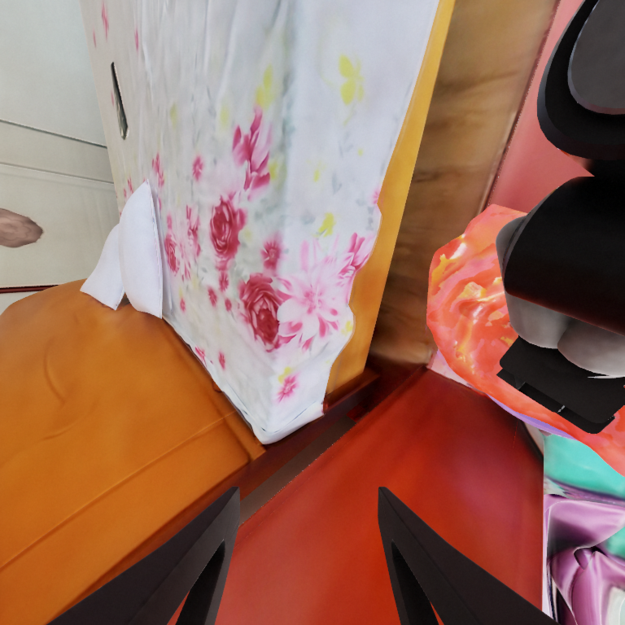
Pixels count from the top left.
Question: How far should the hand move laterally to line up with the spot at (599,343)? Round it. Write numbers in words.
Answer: right: fourteen centimetres

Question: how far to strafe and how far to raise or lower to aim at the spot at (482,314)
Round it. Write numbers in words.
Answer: right: twenty-nine centimetres and up: five centimetres

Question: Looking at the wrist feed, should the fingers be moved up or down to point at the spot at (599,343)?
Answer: up

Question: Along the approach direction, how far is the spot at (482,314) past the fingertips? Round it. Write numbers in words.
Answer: thirty centimetres

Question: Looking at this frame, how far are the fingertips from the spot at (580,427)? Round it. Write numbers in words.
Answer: twenty-three centimetres

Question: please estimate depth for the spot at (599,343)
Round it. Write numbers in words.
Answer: eleven centimetres

